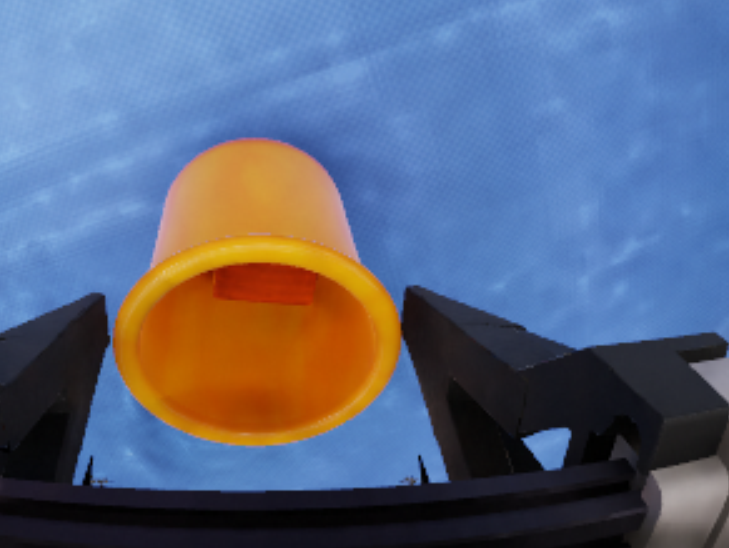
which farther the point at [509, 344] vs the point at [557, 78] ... The point at [557, 78]
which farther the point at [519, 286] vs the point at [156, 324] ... The point at [519, 286]
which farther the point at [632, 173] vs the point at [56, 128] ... The point at [632, 173]
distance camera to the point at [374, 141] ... 6.8 inches
